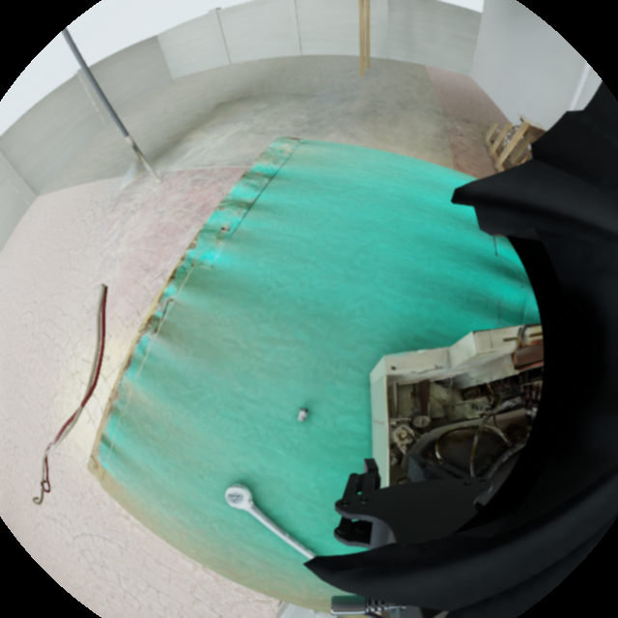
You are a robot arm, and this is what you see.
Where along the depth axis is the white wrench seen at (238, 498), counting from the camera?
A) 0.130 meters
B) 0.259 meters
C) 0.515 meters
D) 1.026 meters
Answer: B)
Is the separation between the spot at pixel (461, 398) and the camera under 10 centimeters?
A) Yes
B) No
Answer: B)
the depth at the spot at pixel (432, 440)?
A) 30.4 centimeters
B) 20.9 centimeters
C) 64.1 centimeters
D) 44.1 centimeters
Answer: B)
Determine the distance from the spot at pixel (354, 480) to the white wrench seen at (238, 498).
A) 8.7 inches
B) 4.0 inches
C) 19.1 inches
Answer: A)
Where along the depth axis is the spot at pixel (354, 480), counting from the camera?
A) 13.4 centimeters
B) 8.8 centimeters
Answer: A)
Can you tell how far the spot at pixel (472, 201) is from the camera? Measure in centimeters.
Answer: 1.4 centimeters
